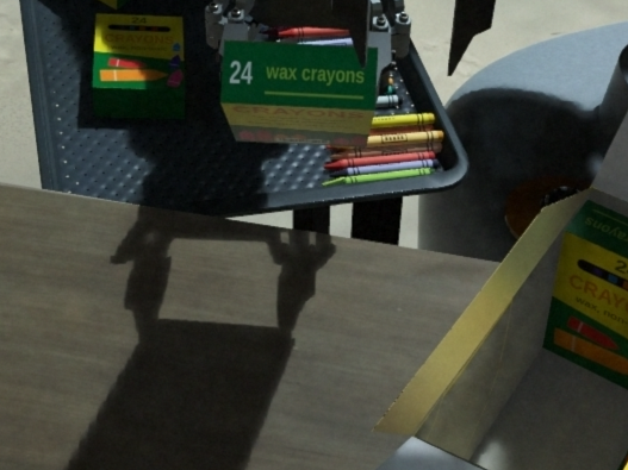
### Say the depth of the crayon box at <277, 74>.
A) 30 centimeters
B) 48 centimeters
B)

### Please report the distance between the lens and pixel <473, 167>.
A) 192 centimeters
B) 96 centimeters
C) 387 centimeters
B)

### In three-dimensional space, how far apart are the crayon box at <277, 74> and pixel <175, 100>?
A) 128 centimeters
B) 36 centimeters
C) 240 centimeters
D) 68 centimeters
B)

### Distance of pixel <325, 126> from the lens?
A) 52 centimeters
B) 34 centimeters
C) 22 centimeters
A)

